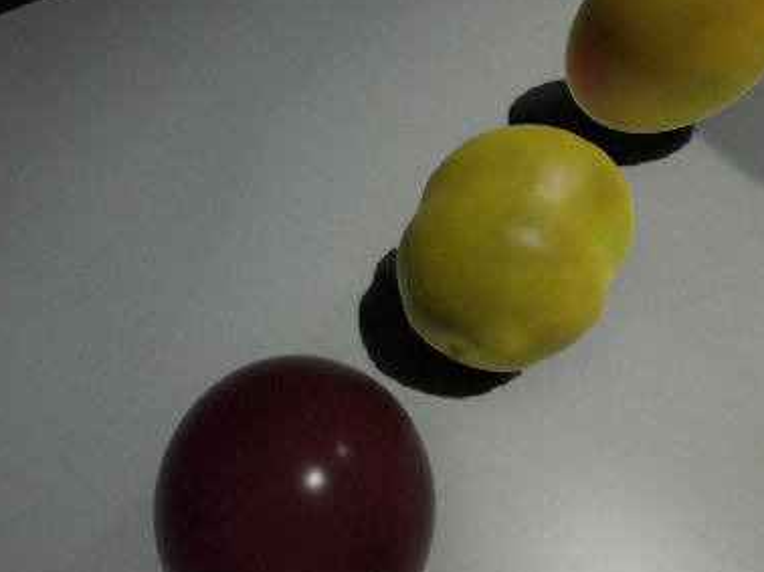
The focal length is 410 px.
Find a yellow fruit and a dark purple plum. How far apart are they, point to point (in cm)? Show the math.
Yellow fruit: at (528, 273), depth ≈ 7.7 cm
Dark purple plum: at (288, 524), depth ≈ 5.3 cm
Offset across the image ≈ 5.5 cm
Depth offset = 7.7 - 5.3 = 2.4 cm
Total distance = √(offset across the image² + depth offset²) = √(5.5² + 2.4²) = 6.0 cm
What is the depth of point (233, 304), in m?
0.137
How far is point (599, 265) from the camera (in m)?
0.080
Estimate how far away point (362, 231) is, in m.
0.147
